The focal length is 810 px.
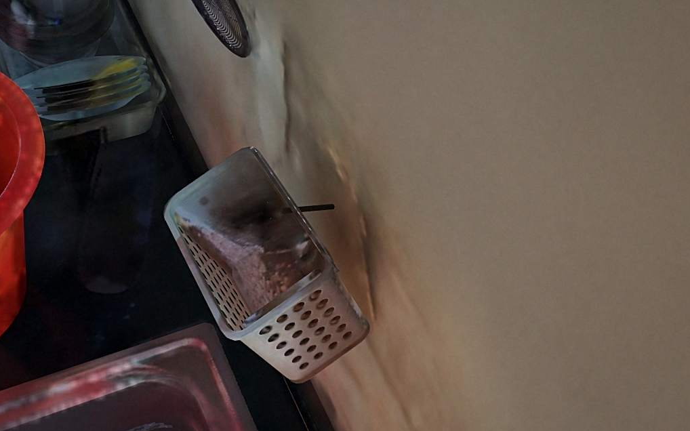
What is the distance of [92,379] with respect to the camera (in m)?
1.046

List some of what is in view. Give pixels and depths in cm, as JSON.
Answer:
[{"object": "wall basket", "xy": [254, 220], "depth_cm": 84.4}, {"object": "sink", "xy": [194, 354], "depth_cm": 108.8}]

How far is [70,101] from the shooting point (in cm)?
116.3

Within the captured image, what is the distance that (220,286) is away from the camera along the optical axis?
2.516ft

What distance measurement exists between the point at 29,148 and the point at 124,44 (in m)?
0.541

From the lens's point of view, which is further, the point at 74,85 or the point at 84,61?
the point at 84,61

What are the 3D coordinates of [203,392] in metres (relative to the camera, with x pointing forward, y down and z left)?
(1.055, 0.231, 0.186)

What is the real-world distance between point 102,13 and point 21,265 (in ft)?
1.602

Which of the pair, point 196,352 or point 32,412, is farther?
point 196,352

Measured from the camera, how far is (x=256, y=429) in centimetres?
102.6

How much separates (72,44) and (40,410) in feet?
1.942

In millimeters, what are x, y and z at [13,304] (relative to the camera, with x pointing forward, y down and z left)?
(1046, 115, 429)

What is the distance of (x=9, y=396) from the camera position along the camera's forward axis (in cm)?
101.4

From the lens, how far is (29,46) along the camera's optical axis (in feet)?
4.198

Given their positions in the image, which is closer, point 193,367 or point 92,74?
point 193,367

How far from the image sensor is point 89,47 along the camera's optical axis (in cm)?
134.0

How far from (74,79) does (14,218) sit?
37.1 cm

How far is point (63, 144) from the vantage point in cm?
124.8
